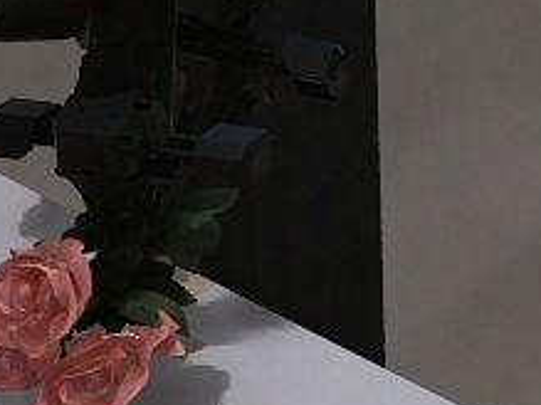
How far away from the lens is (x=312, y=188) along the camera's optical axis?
4.584 metres

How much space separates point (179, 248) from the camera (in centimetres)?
400.1

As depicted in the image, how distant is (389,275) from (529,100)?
0.287 m

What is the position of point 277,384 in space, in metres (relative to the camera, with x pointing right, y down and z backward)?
(0.005, 0.119, -4.062)

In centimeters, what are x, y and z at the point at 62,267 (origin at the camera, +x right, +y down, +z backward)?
(-13.1, 4.1, -390.1)

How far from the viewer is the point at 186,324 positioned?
3957 millimetres

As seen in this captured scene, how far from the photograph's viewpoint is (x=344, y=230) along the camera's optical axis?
15.220 ft

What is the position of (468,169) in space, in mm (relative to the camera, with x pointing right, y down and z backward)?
(175, -30, -5500)

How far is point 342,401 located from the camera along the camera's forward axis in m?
4.045

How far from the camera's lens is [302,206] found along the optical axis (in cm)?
458.2

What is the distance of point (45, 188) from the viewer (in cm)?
549.7

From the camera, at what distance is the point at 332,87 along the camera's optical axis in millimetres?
4097

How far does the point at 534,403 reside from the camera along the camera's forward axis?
522.7 cm

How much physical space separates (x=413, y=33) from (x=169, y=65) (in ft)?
5.626
